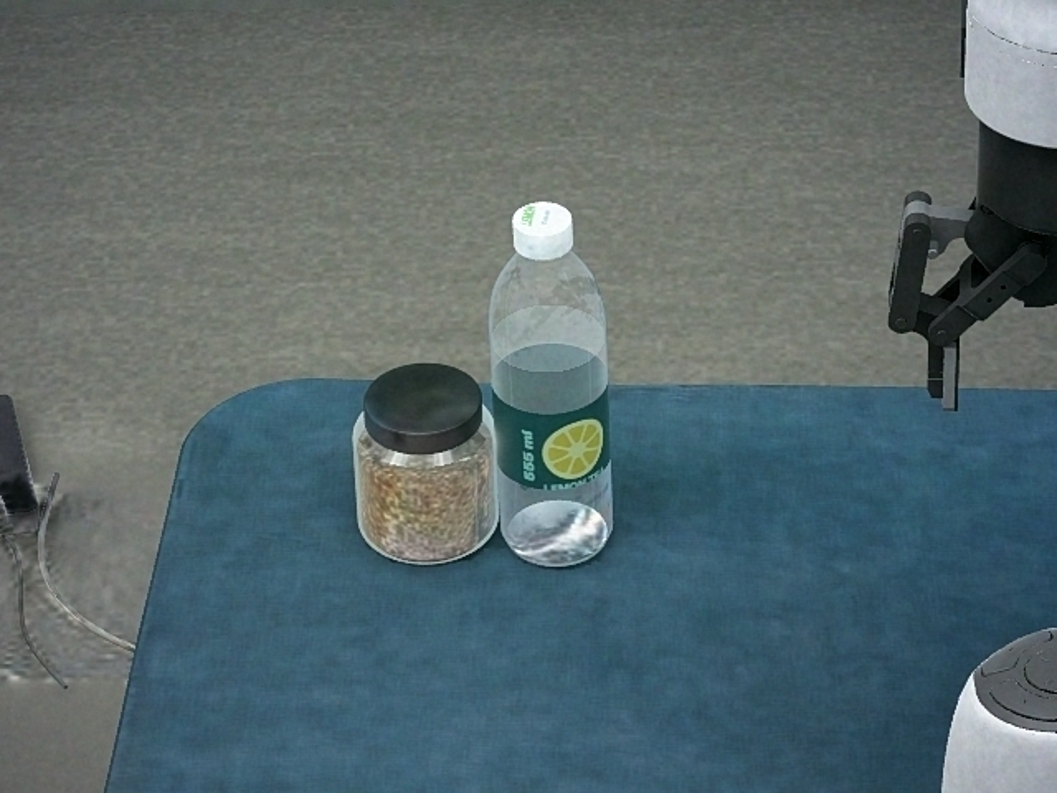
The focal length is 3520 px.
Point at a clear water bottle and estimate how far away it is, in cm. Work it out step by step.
Pixel: (564, 461)
Edge pixels: (494, 411), (609, 406)
Size in pixels = sqrt((609 - 494)**2 + (411 - 406)**2) = 115 px
Actual size ~ 6.2 cm
Distance from the camera = focal length * actual size / size in pixels = 3520 * 6.2 / 115 = 189.8 cm
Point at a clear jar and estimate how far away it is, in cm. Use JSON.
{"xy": [435, 503], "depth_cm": 193.3}
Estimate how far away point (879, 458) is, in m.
2.02
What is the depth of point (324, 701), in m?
1.88
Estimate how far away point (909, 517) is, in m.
1.98
